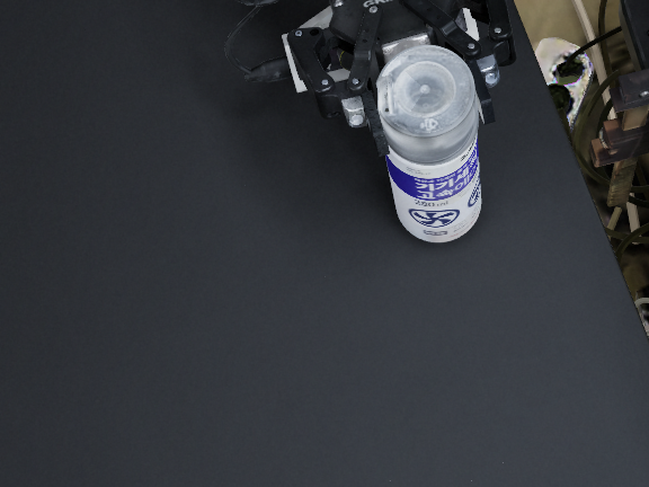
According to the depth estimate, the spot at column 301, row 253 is 4.3 feet from the camera.
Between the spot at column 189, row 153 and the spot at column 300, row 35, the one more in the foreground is the spot at column 300, row 35.
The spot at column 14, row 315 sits 4.3 feet from the camera.
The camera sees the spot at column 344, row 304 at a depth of 4.2 feet.
